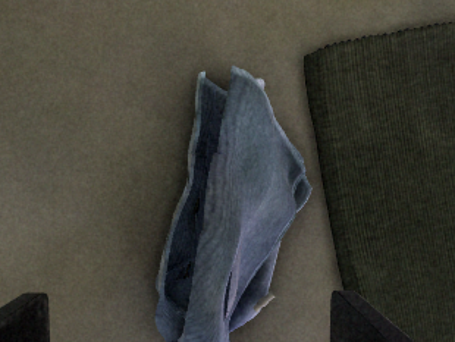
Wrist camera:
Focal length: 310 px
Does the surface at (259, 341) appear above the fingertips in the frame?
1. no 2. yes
1
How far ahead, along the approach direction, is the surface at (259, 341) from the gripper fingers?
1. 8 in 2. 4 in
2
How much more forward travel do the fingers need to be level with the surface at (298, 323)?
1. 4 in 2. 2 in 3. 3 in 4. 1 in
1
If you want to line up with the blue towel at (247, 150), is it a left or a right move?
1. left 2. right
2
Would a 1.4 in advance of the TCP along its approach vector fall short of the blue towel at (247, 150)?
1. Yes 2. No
1
